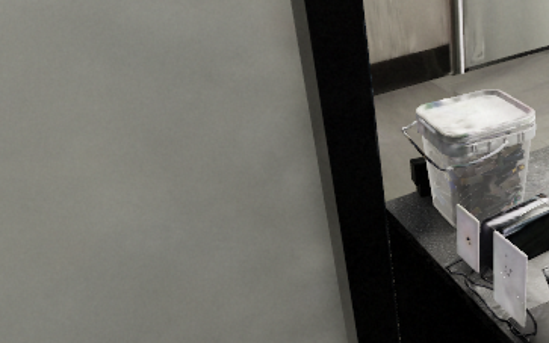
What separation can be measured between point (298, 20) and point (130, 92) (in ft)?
1.20

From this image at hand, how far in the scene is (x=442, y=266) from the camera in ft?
3.87

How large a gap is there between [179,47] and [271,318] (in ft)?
2.46

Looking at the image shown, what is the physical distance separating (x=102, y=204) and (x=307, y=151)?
1.491 ft

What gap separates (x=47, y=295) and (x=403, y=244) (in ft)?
2.56

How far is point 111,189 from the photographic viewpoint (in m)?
1.32

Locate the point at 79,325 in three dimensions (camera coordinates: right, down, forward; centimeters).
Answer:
(-42.1, 34.3, 144.0)

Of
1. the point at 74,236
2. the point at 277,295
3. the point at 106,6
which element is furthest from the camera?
the point at 277,295

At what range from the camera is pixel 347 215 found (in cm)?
140.1

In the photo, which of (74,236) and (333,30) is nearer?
(333,30)

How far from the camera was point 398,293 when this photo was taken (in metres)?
1.53

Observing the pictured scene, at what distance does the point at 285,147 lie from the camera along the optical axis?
1393 mm

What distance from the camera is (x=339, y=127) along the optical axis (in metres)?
1.30

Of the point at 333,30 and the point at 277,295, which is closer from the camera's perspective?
the point at 333,30

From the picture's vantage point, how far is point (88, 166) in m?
1.29

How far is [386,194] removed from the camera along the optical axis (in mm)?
3071

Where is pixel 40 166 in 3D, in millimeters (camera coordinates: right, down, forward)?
(-444, -11, 1265)
